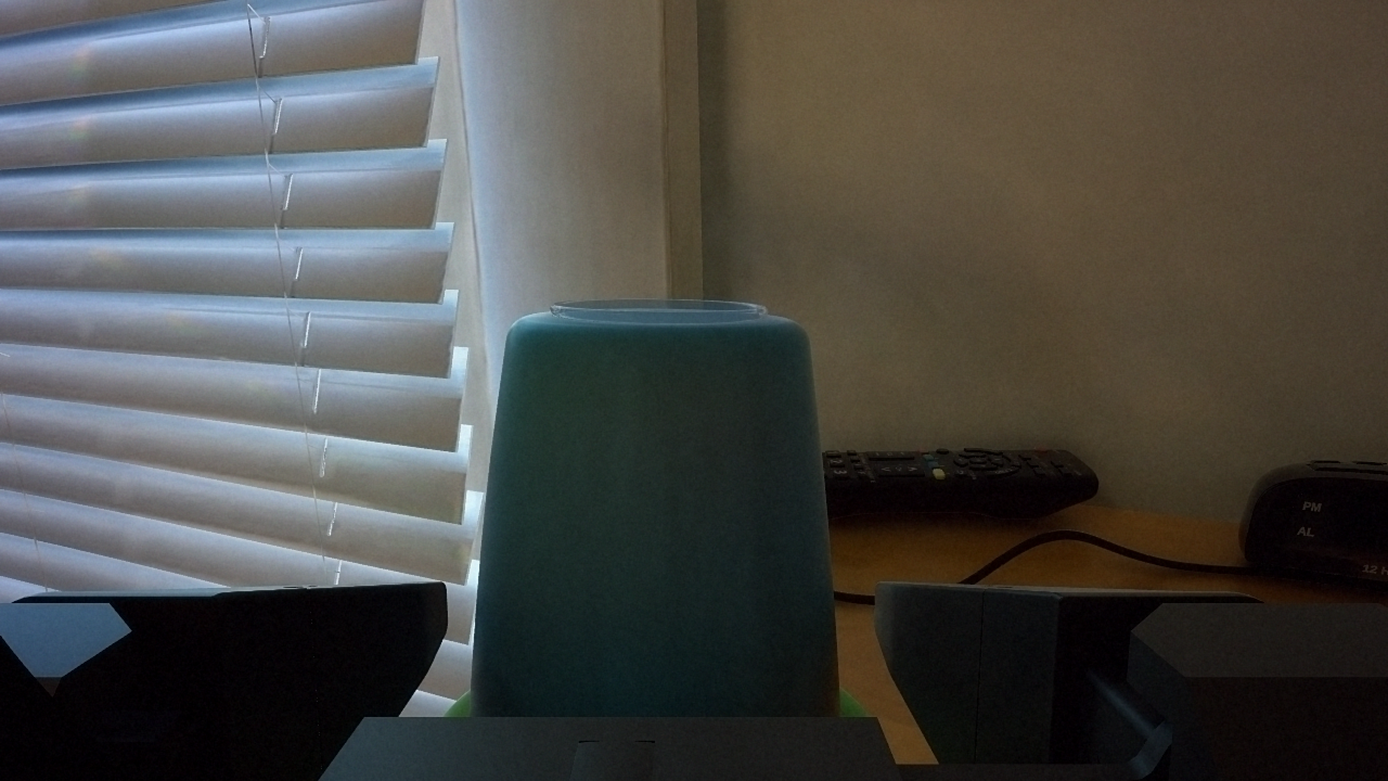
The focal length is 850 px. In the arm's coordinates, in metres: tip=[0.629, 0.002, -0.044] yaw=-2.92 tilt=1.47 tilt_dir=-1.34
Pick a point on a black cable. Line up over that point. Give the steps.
Black cable: pixel (1013, 553)
Going straight down, the gripper lands at: (665, 710)
Error right in the image ≈ 0.133 m
Error up in the image ≈ 0.153 m
Image right, in the arm's axes = (cos(yaw), sin(yaw)) = (cos(-2.92), sin(-2.92)) = (-0.976, -0.220)
Image up, in the arm's axes = (-sin(yaw), cos(yaw)) = (0.220, -0.976)
Move = error right × image right + error up × image up = 0.133 × (-0.976, -0.220) + 0.153 × (0.220, -0.976) = (-0.096, -0.179) m
New position = tip + move = (0.629, 0.002) + (-0.096, -0.179) = (0.533, -0.177) m
Distance to move = √((-0.096)² + (-0.179)²) = 0.203 m
Lined up before the move (within 0.02 m)? 0.203 ≥ 0.02, so no
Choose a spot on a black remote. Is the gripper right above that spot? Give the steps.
Black remote: pixel (1038, 483)
Going straight down, the gripper lands at: (665, 710)
Error right in the image ≈ 0.167 m
Error up in the image ≈ 0.218 m
Image right, in the arm's axes = (cos(yaw), sin(yaw)) = (cos(-2.92), sin(-2.92)) = (-0.976, -0.220)
Image up, in the arm's axes = (-sin(yaw), cos(yaw)) = (0.220, -0.976)
Move = error right × image right + error up × image up = 0.167 × (-0.976, -0.220) + 0.218 × (0.220, -0.976) = (-0.115, -0.250) m
New position = tip + move = (0.629, 0.002) + (-0.115, -0.250) = (0.514, -0.248) m
Distance to move = √((-0.115)² + (-0.250)²) = 0.275 m
Lined up (within 0.02 m)? 0.275 ≥ 0.02, so no
